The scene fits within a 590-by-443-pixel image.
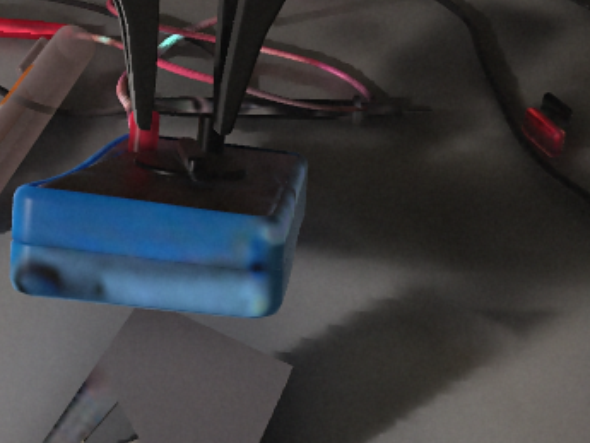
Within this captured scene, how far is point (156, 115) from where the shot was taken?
0.322 metres

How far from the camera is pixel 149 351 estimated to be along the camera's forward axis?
27.1 cm

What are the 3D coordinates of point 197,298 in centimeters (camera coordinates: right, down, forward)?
(-2.3, 1.8, 24.1)

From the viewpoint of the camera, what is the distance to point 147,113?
11.52 inches

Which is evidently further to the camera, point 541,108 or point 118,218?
point 541,108

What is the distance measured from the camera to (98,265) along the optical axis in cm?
24.2

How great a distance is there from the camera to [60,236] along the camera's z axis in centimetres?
24.1

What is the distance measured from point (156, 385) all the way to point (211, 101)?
6.65 inches

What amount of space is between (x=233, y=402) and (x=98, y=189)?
6.5 cm

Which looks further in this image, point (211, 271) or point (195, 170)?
point (195, 170)

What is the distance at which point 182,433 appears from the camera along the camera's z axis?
26.6 centimetres

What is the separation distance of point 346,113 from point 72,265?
0.644ft

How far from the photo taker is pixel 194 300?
241mm

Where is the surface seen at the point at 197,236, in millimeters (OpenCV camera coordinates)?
(-23, 4, 239)

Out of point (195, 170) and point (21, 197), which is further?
point (195, 170)

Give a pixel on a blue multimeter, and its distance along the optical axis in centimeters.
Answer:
(129, 245), 24.0 centimeters

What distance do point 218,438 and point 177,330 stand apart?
3.0cm

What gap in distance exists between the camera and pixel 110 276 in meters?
0.242
